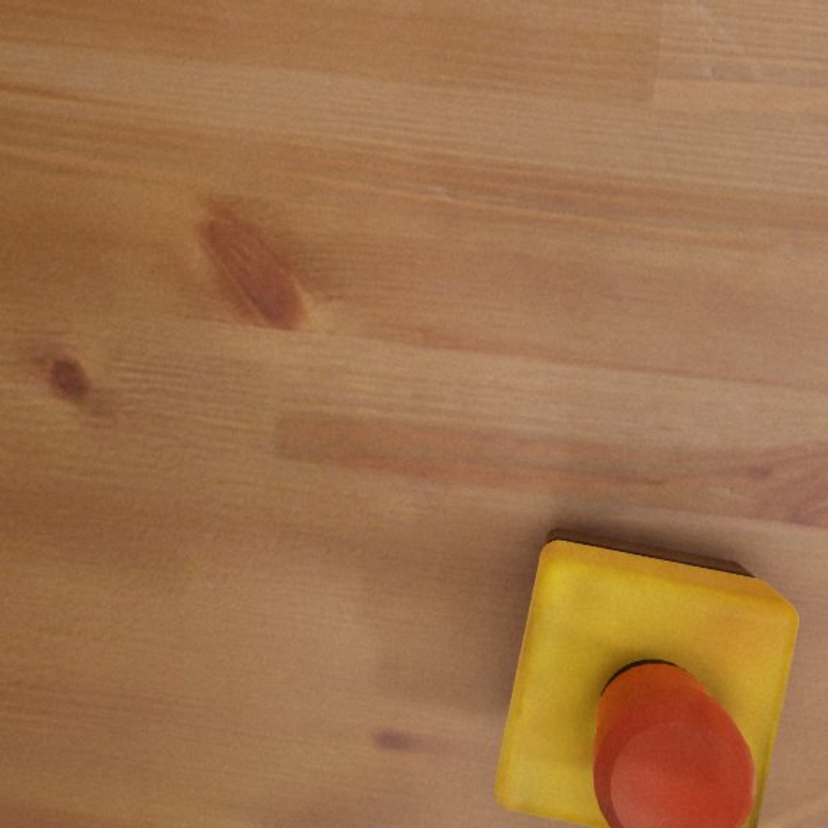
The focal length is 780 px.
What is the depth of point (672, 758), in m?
0.172
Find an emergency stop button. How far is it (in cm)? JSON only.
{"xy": [670, 653], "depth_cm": 21.5}
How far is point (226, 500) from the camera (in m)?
0.288
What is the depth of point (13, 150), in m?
0.290
